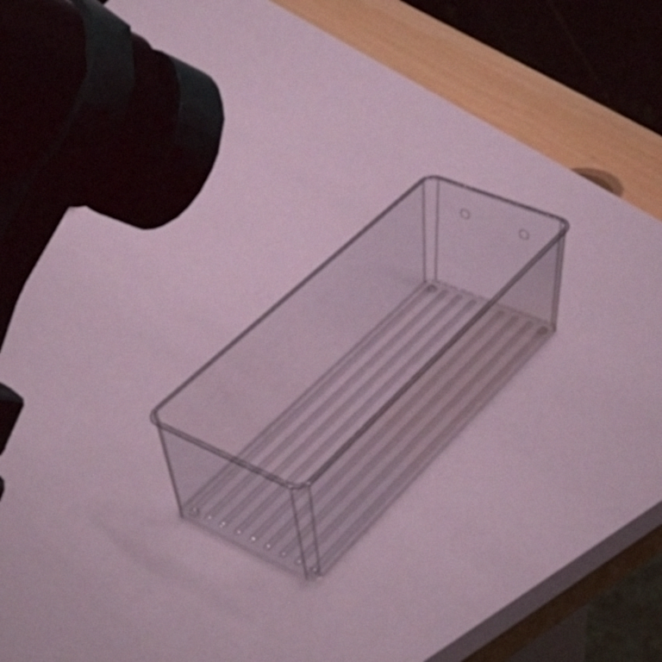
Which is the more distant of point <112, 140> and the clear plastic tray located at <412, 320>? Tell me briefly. The clear plastic tray located at <412, 320>, by depth.
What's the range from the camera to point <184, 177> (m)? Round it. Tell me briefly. 0.47 meters, roughly.
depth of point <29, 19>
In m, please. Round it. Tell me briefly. About 0.43 meters.
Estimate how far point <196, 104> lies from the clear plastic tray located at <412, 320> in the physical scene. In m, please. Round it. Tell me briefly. ~0.52 meters
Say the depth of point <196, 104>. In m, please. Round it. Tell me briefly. Depth: 0.47 meters.
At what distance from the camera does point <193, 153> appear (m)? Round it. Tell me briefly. Around 0.47 meters.
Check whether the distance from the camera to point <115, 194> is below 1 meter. Yep
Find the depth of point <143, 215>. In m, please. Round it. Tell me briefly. Maybe 0.48 meters.
